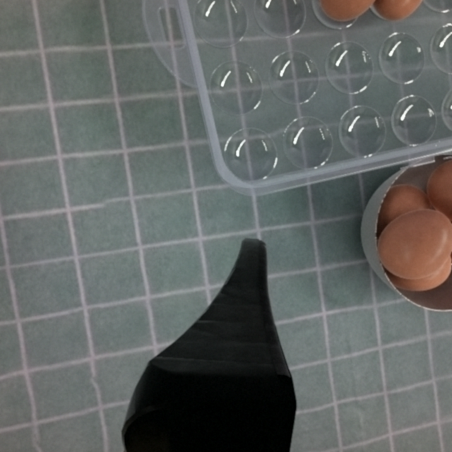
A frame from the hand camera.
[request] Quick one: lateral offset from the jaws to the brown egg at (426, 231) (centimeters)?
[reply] 7.8 centimeters to the right.
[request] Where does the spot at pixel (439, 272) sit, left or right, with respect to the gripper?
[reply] Right.
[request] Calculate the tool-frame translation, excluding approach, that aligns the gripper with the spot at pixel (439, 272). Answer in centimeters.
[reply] 10.8 centimeters to the right, 8.6 centimeters down.
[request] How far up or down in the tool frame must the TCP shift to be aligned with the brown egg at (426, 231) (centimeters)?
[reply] 4.2 centimeters down.
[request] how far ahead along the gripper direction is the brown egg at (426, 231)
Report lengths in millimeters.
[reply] 91 millimeters.
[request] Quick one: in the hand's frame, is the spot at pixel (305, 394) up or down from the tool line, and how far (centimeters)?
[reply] 19.8 centimeters down.
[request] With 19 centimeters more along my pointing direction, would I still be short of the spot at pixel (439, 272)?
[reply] No.
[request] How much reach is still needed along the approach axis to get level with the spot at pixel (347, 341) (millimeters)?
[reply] 108 millimeters.
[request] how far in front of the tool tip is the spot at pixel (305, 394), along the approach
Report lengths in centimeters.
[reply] 8.2 centimeters.
